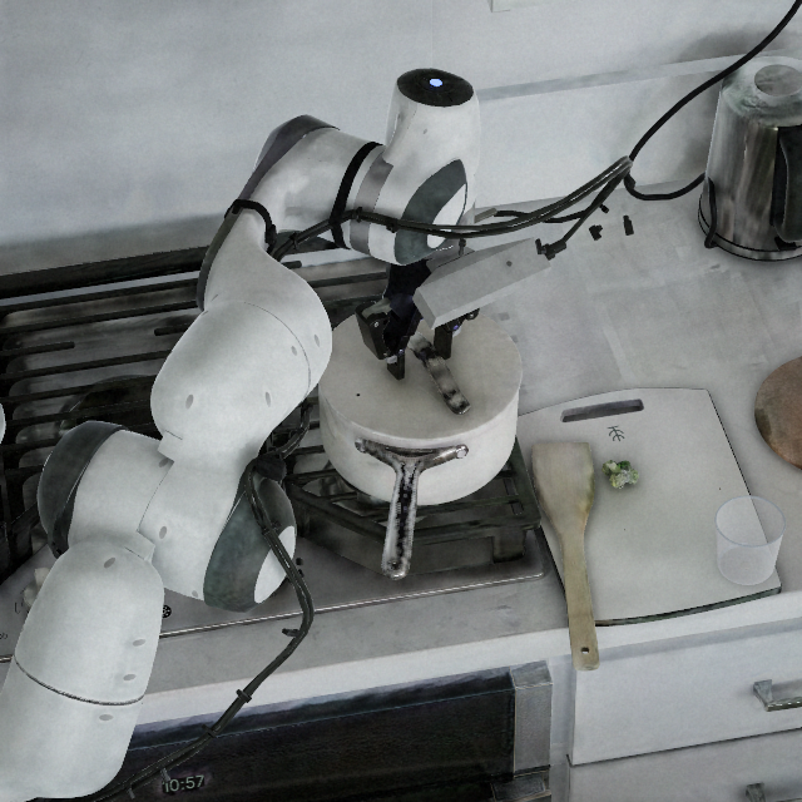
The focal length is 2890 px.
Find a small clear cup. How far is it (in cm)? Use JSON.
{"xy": [742, 554], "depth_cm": 279.9}
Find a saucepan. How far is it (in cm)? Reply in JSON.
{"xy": [395, 481], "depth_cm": 274.3}
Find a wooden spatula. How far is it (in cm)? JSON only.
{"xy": [564, 481], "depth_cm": 293.2}
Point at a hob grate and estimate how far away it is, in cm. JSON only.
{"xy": [15, 478], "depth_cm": 291.4}
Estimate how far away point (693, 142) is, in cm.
325.7
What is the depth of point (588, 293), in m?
3.159
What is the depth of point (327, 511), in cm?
286.0
